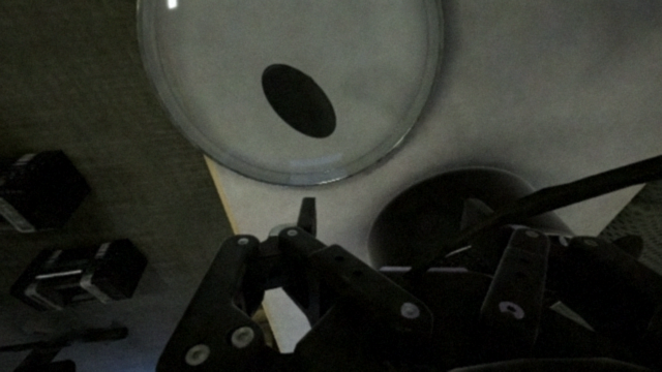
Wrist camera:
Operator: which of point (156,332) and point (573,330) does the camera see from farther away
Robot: point (156,332)
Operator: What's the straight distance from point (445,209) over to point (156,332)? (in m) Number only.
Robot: 1.717
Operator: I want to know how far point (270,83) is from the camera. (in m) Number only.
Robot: 0.183
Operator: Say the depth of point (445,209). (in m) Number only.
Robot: 0.280
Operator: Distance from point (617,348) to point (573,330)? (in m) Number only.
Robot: 0.008
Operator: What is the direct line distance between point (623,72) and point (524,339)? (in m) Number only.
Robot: 0.348
